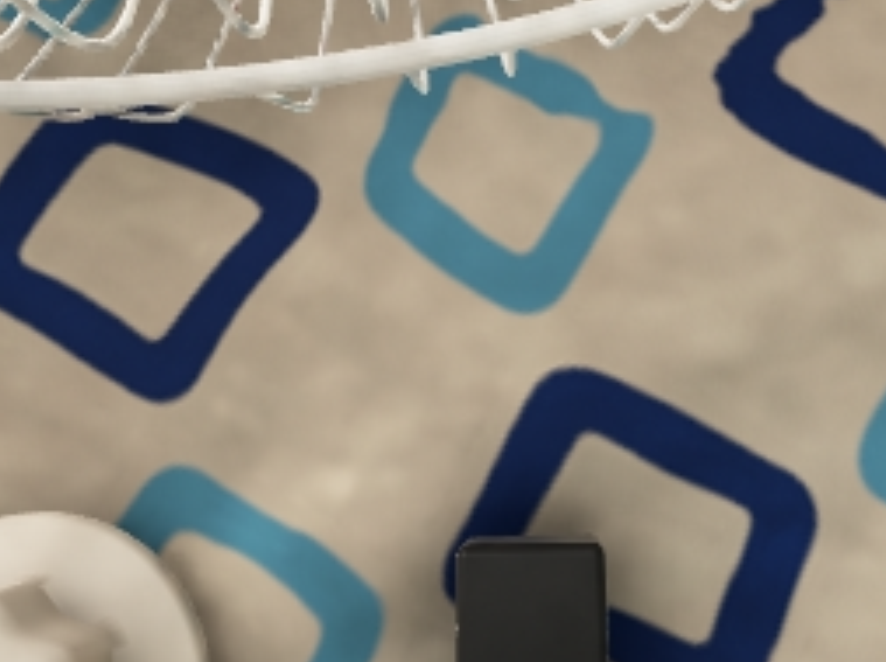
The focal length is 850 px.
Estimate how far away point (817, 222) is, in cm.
13.8
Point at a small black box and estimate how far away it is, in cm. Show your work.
Location: (509, 649)
Edges: (456, 623), (609, 623)
Span in the image = 609 - 456 = 153 px
Physical span ~ 2.1 cm
Depth = focal length * physical span / span in the image = 850 * 2.1 / 153 = 11.7 cm
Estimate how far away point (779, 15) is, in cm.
15.5
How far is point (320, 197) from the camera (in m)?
0.15
